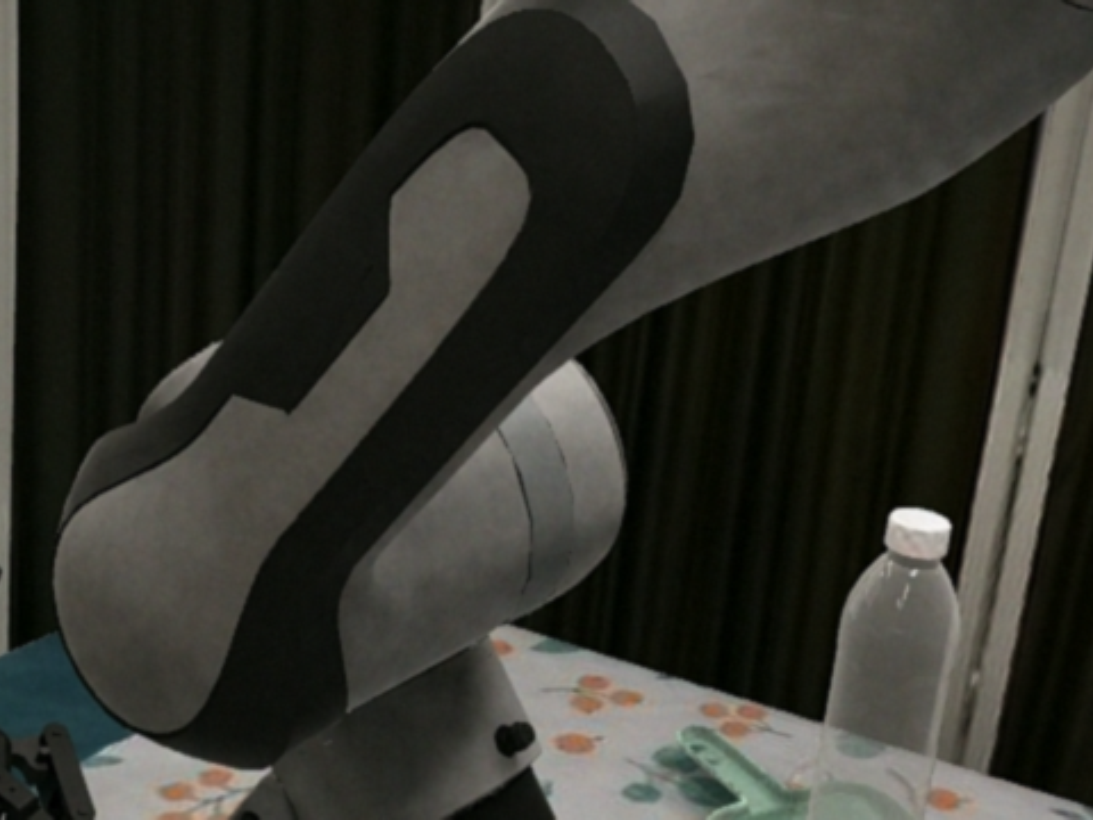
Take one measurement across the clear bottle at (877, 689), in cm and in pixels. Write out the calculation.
Real size: about 5.6 cm
Edge pixels: (831, 681), (946, 701)
Size in pixels = sqrt((946 - 831)^2 + (701 - 681)^2) = 117 px
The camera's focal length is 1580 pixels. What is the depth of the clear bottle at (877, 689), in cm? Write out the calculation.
Depth = focal length * real size / size in pixels = 1580 * 5.6 / 117 = 75.6 cm
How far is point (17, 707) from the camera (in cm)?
92.3
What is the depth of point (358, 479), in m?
0.365
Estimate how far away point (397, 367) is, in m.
0.351
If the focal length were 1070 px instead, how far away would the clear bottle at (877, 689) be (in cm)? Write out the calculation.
Depth = focal length * real size / size in pixels = 1070 * 5.6 / 117 = 51.2 cm
